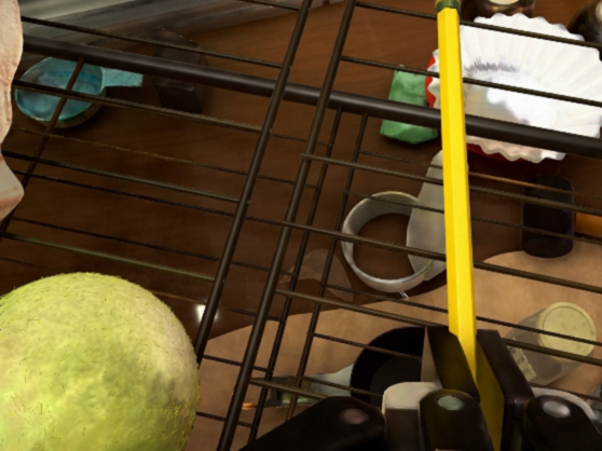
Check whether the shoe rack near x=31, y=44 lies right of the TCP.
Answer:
no
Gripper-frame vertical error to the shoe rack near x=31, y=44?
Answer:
3.6 inches up
